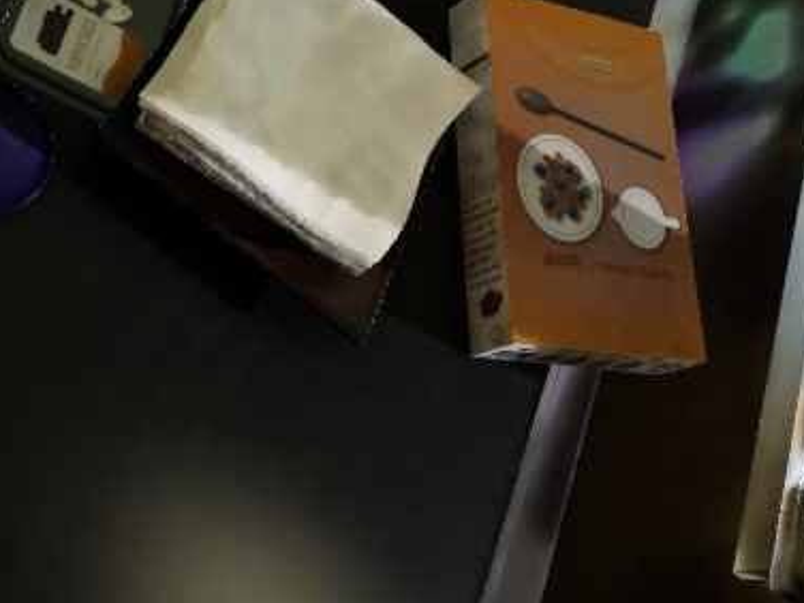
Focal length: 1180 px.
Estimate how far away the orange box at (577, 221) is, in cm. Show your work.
Physical size ~ 29.2 cm
Opposite edges: (563, 6), (588, 367)
Size in pixels = sqrt((588 - 563)**2 + (367 - 6)**2) = 362 px
Distance from the camera = focal length * physical size / size in pixels = 1180 * 29.2 / 362 = 95.2 cm
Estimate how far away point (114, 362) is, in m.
0.726
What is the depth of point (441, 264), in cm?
88.1
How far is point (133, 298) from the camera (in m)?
0.745
